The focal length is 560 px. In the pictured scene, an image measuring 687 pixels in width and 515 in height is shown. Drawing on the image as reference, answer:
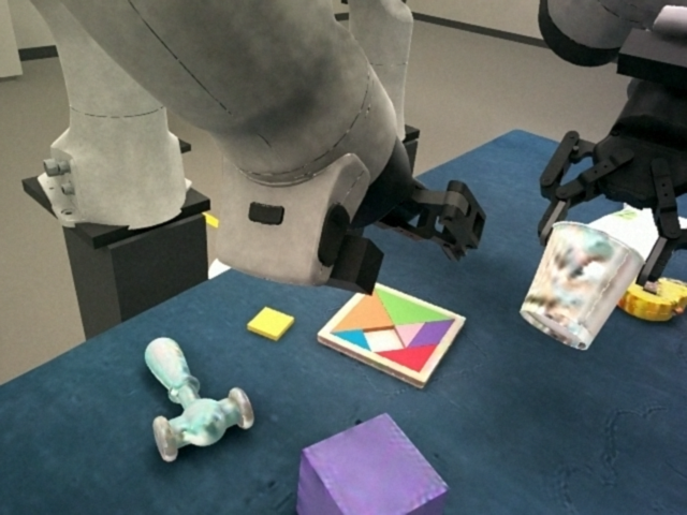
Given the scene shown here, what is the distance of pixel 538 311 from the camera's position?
0.44 meters

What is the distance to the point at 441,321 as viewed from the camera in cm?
60.6

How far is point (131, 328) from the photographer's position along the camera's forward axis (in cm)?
56.6

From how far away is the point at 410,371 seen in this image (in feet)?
1.76

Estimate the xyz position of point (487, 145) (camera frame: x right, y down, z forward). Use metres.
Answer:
(0.287, -0.223, 1.114)

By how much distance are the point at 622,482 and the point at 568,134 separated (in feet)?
0.98

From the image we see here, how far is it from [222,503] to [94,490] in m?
0.10

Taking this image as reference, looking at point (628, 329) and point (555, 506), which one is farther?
point (628, 329)

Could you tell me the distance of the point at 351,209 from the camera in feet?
0.96

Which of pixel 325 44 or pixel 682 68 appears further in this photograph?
pixel 682 68

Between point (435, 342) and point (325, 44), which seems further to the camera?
point (435, 342)

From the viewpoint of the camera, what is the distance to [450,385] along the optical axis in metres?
0.54

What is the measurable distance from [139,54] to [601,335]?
581 mm

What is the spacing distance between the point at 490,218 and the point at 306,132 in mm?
638

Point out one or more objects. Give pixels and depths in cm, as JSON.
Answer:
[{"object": "toy hammer", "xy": [171, 433], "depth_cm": 42.3}, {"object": "purple parallelogram tile", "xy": [428, 333], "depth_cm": 58.7}, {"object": "green triangle tile", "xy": [399, 305], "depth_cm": 62.4}, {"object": "red triangle tile", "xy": [403, 355], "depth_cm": 55.4}, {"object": "small yellow square tile", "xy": [269, 322], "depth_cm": 58.4}, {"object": "tangram puzzle tray", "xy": [345, 347], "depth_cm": 55.8}]

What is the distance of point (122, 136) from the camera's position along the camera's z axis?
65.9 cm

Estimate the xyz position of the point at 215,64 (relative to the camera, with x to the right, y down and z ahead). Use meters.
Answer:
(-0.046, -0.069, 0.201)

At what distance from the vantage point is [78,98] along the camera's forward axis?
63.8 centimetres
